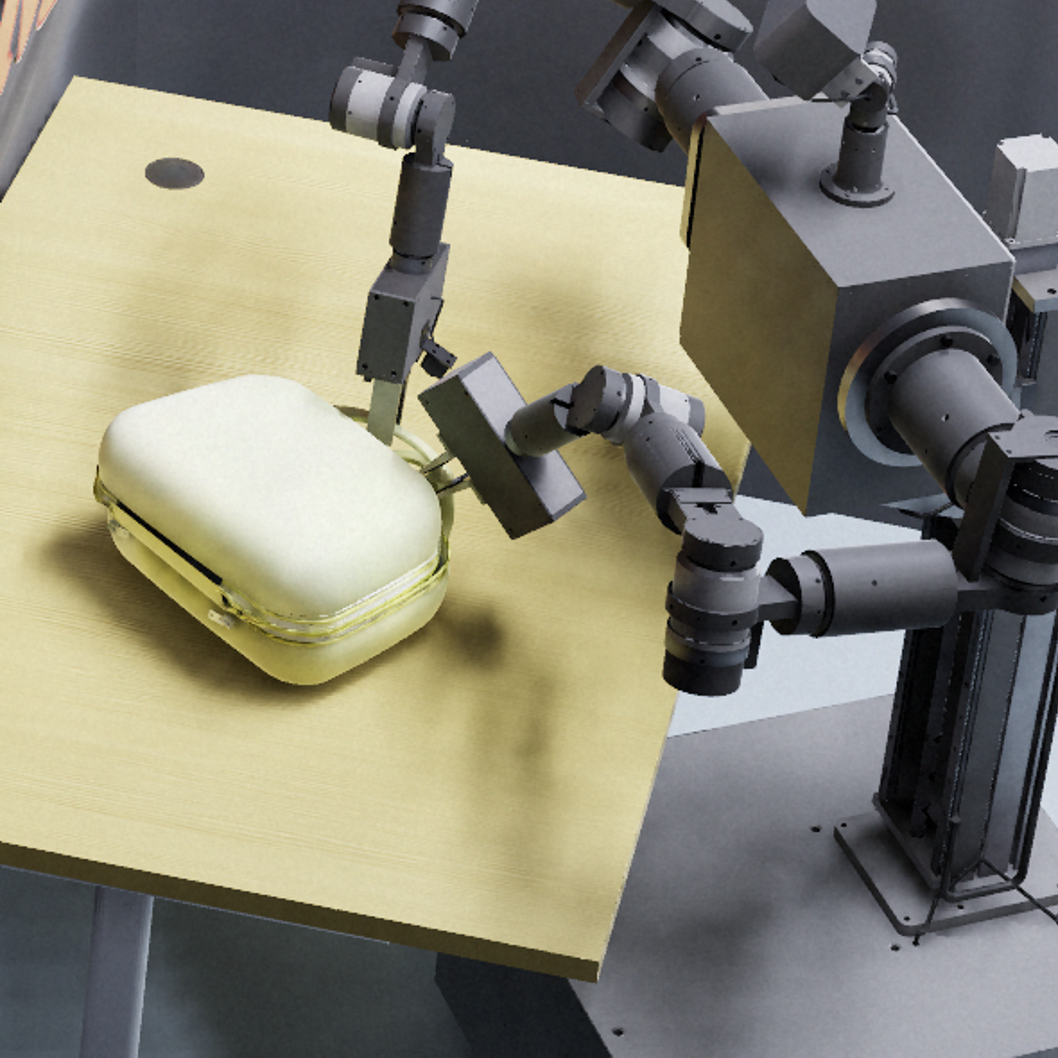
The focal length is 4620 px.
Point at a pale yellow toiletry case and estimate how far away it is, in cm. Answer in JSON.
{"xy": [273, 528], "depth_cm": 403.1}
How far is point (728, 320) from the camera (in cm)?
419.6
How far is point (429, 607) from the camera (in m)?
4.138
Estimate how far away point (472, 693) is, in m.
4.121
